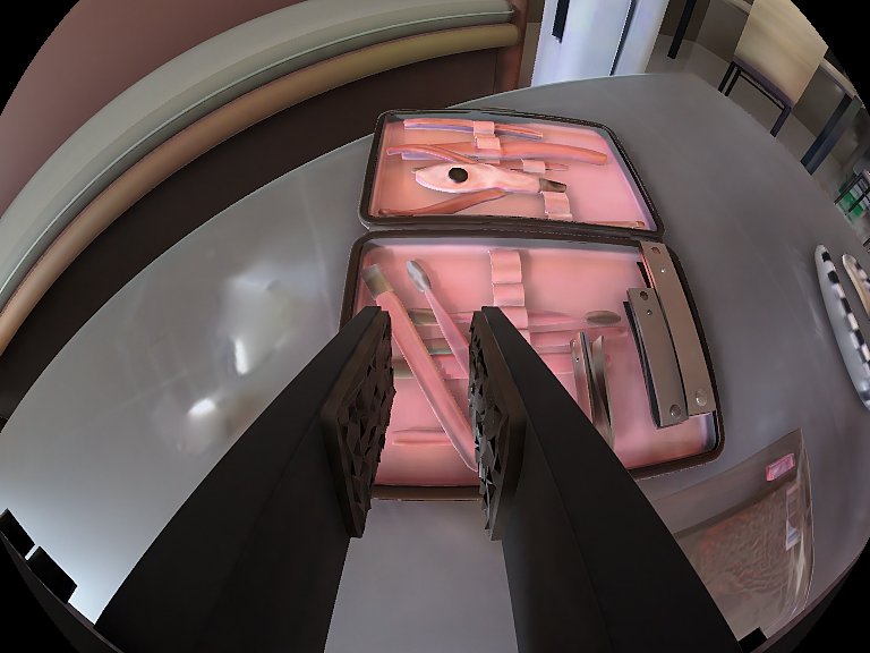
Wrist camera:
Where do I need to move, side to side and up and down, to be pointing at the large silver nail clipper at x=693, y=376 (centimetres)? 10.0 right, 1.6 down
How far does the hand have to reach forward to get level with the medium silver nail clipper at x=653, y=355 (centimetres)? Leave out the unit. 2.2
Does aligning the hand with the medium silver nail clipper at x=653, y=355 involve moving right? yep
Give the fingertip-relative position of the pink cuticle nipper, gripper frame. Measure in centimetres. 1.1 right, 5.7 up, 8.8 forward
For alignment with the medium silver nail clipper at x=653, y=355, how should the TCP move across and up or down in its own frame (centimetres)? 8.2 right, 1.0 down
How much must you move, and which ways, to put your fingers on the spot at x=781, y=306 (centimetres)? 22.0 right, 0.4 up, 5.3 forward
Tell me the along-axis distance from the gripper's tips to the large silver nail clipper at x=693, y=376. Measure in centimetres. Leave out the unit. 1.4
